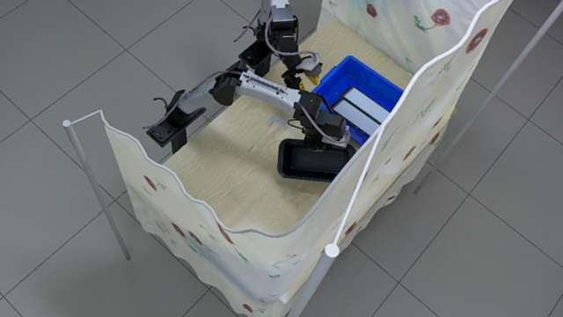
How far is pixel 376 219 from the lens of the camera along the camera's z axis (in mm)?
2714

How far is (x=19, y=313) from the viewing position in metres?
2.363

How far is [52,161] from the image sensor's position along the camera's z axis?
8.781ft

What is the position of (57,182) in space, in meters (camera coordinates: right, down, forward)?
(-1.028, 0.111, 2.633)

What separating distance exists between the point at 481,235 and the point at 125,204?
167.8cm

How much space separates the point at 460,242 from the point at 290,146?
121.9 cm

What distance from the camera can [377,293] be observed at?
100.57 inches

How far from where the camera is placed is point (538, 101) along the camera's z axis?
3125 millimetres

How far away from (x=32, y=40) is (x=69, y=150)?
687mm

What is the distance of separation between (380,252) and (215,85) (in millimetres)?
1309

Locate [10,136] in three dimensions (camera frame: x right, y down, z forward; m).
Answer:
(-1.280, -0.106, 2.713)

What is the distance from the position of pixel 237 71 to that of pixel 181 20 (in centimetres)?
161.8

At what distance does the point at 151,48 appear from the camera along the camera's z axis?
9.902 ft

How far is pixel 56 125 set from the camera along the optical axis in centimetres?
276.2

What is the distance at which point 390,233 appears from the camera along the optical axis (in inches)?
105.86

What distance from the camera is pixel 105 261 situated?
8.178ft

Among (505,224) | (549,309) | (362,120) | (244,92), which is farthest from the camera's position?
(505,224)

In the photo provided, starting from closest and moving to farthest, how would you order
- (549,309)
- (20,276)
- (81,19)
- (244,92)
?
(244,92) → (20,276) → (549,309) → (81,19)

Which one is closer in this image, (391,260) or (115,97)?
(391,260)

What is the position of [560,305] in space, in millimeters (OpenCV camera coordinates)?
(1275, 672, 2617)

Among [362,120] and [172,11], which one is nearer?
[362,120]

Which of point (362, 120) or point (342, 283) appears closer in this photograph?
point (362, 120)

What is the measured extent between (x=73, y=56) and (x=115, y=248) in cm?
106.7
